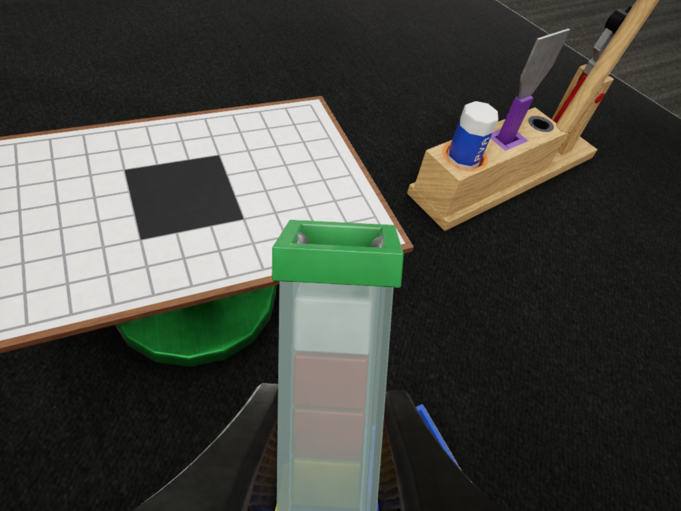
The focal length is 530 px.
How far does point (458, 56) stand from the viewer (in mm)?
600

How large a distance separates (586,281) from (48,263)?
36.5 centimetres

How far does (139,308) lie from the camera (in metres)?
0.233

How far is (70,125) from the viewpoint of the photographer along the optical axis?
0.445m

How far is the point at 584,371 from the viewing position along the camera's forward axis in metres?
0.359

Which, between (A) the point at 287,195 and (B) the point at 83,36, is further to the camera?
(B) the point at 83,36

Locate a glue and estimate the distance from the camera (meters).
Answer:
(465,150), 0.388 meters

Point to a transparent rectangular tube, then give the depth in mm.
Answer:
[331,337], 99 mm

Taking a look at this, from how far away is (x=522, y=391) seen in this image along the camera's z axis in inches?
13.52

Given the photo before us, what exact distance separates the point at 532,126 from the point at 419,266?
159 mm

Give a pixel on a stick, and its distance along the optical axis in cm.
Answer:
[586, 92], 34.5 cm

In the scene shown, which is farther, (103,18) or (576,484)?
(103,18)

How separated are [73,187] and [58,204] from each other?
0.013 metres

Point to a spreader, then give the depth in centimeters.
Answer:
[549, 42], 36.1 centimeters

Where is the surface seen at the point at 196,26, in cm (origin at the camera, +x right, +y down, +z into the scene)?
(-15.4, -24.4, 56.8)

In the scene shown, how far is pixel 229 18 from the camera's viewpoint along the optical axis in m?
0.587

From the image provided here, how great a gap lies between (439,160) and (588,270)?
0.489 ft

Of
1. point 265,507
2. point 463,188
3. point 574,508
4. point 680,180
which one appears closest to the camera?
point 265,507

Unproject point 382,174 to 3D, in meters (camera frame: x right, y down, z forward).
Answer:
(0.036, -0.069, 0.458)

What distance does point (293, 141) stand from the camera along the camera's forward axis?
0.317 metres

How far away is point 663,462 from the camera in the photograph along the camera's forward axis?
0.325 m
